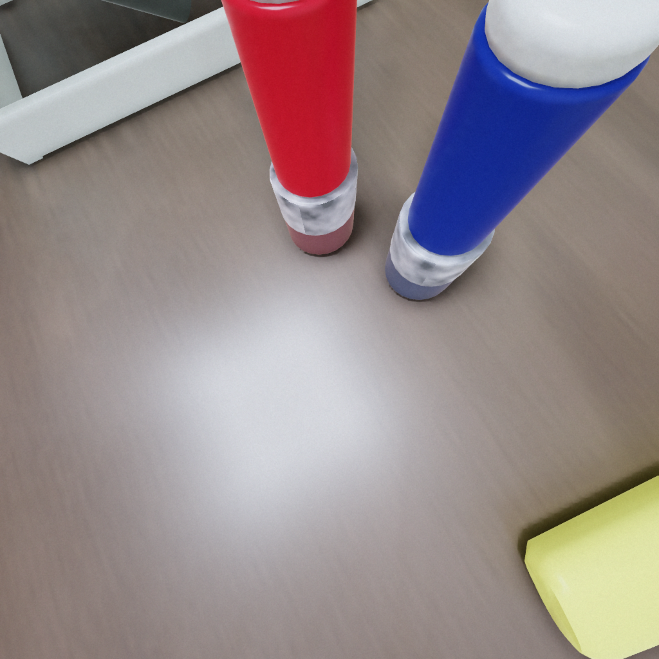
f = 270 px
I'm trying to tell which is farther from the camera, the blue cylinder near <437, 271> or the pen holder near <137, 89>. pen holder
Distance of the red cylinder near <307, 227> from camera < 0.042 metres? no
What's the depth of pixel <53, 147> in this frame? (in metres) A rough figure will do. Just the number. 0.11
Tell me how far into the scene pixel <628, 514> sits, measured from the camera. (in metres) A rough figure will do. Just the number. 0.06
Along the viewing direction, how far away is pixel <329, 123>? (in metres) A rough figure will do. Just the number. 0.05
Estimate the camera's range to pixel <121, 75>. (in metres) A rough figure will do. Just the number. 0.10
